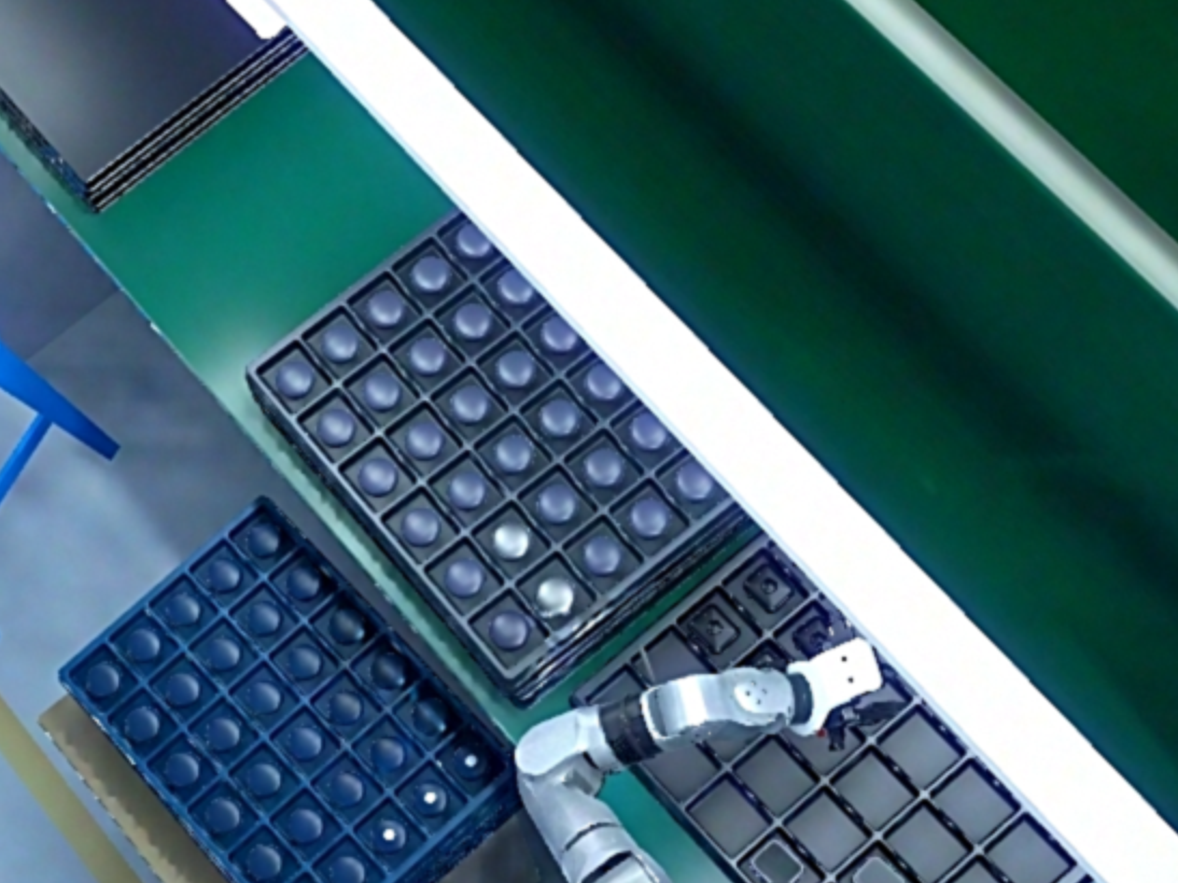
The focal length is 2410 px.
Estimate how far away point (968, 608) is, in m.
2.401
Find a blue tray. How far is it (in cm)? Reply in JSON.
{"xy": [395, 802], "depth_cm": 259.7}
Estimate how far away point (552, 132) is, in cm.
263.6
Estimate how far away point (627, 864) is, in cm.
204.4
